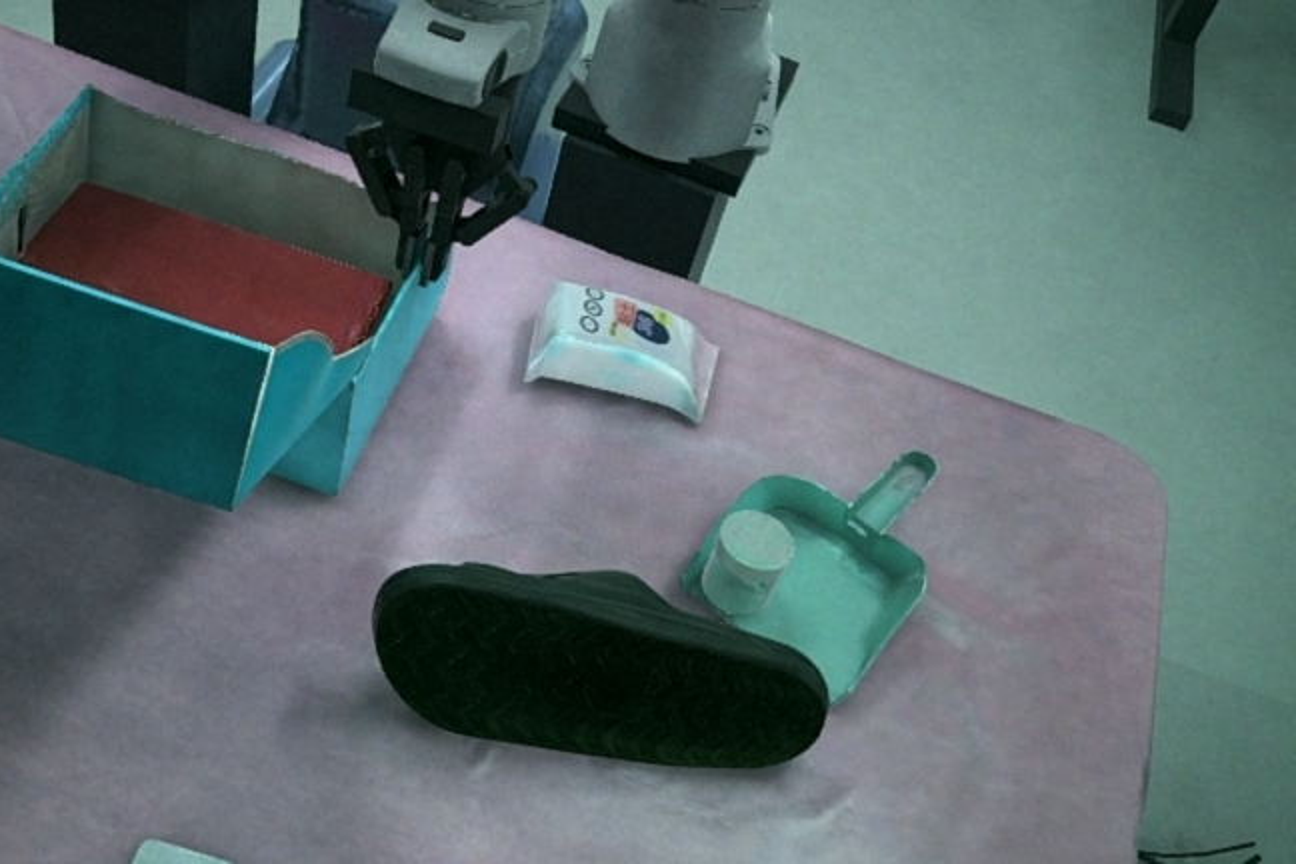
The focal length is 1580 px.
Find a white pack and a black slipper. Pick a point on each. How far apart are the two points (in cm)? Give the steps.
White pack: at (621, 341), depth ≈ 112.2 cm
Black slipper: at (711, 679), depth ≈ 90.9 cm
Offset across the image ≈ 21.0 cm
Depth offset = 112.2 − 90.9 = 21.3 cm
Distance = √(offset across the image² + depth offset²) = √(21.0² + 21.3²) = 29.9 cm
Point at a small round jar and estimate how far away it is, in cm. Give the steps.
Position in the image: (721, 591)
Edges: (704, 573), (767, 602)
Size in the image = √((767 − 704)² + (602 − 573)²) = 69 px
Physical size ≈ 4.5 cm
Depth = focal length × physical size ÷ size in the image = 1580 × 4.5 ÷ 69 = 103.0 cm
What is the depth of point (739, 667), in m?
0.91
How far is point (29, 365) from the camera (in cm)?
78.0
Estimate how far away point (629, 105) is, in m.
1.32
